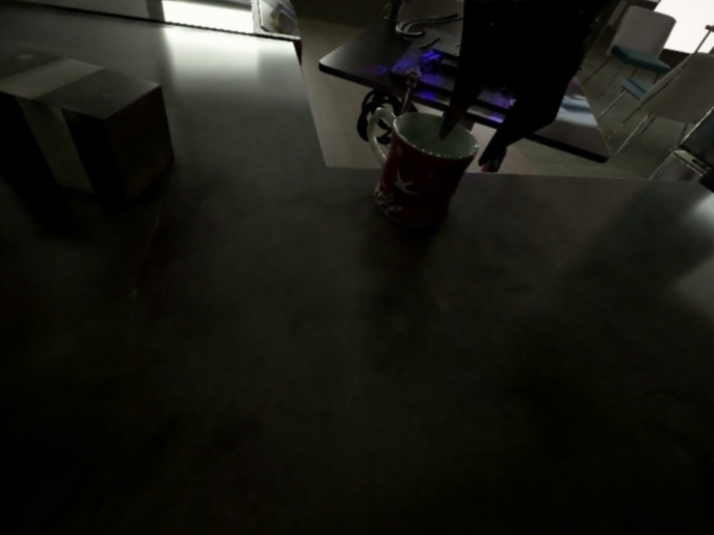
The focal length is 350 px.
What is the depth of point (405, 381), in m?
0.271
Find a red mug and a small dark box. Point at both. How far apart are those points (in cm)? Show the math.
Red mug: pixel (422, 199), depth ≈ 37.8 cm
Small dark box: pixel (81, 140), depth ≈ 29.9 cm
Gap in the image plane ≈ 30.4 cm
Depth gap = 37.8 - 29.9 = 7.9 cm
Straight-line distance = √(gap in the image plane² + depth gap²) = √(30.4² + 7.9²) = 31.4 cm
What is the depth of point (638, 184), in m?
0.599
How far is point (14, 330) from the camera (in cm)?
24.1
